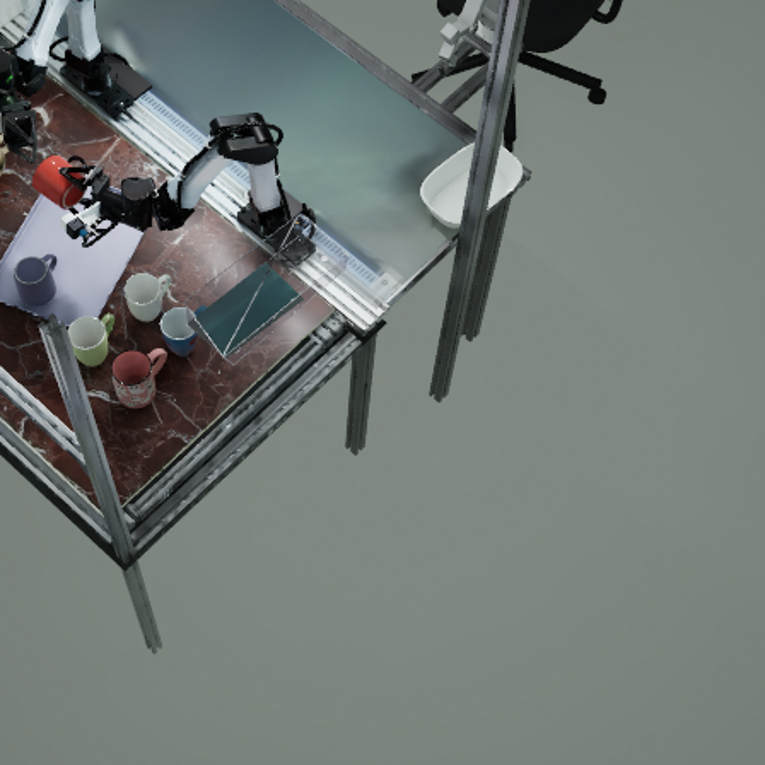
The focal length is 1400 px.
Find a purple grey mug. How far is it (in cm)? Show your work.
Position in the image: (31, 292)
Edge pixels: (35, 256), (35, 306)
Apparent span = 306 - 256 = 50 px
Actual span ≈ 11.5 cm
Depth = focal length * actual span / apparent span = 1400 * 11.5 / 50 = 322.0 cm
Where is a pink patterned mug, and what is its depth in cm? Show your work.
Position in the image: (139, 369)
Edge pixels: (139, 350), (139, 408)
Apparent span = 408 - 350 = 58 px
Actual span ≈ 13.0 cm
Depth = focal length * actual span / apparent span = 1400 * 13.0 / 58 = 313.8 cm
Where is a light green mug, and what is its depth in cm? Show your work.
Position in the image: (84, 340)
Edge pixels: (91, 316), (91, 367)
Apparent span = 367 - 316 = 51 px
Actual span ≈ 11.2 cm
Depth = focal length * actual span / apparent span = 1400 * 11.2 / 51 = 307.5 cm
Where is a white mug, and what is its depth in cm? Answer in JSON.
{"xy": [142, 299], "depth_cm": 317.2}
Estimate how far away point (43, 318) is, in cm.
315.7
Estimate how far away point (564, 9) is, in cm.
401.6
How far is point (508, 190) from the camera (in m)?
3.327
